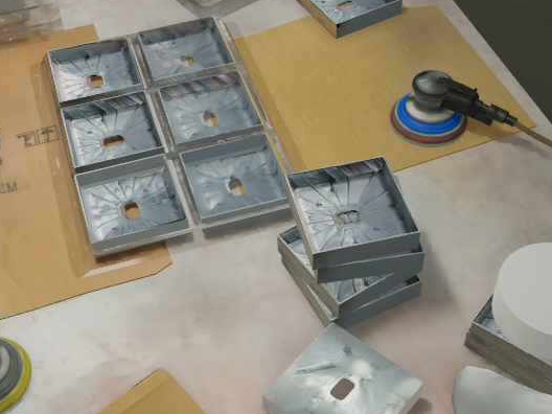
What depth would a depth sensor at the camera report for the upturned silver box seen at (319,363)?
Around 1075 mm
What's the z-distance of the spot at (330,266) from the camera?
Around 1089 mm
How far off is the spot at (257,120) from whoever took this picture?
Around 1357 mm
Looking at this photo, what's the depth of the spot at (416,229)?
Around 1089 mm
In this picture, how far from the camera is the spot at (332,225)?
Around 1128 mm
Looking at this photo, what's the depth of the spot at (407,392)?
Around 1048 mm
How far off is the spot at (16,383) from whoever took this picture?
Around 1080 mm
From where this photo was taken, how far away is the spot at (145,189)?
Around 1288 mm
